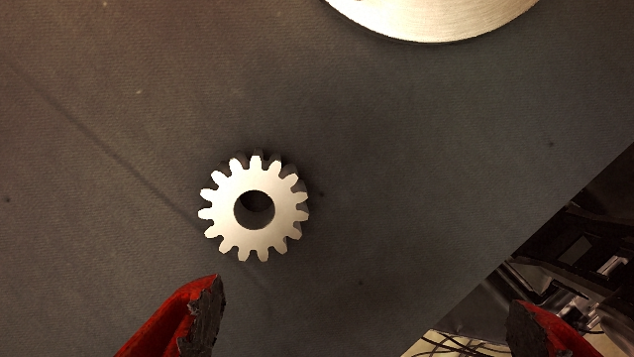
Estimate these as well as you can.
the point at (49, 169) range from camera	18 centimetres
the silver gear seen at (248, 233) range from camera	16 centimetres
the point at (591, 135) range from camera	20 centimetres
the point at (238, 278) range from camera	19 centimetres
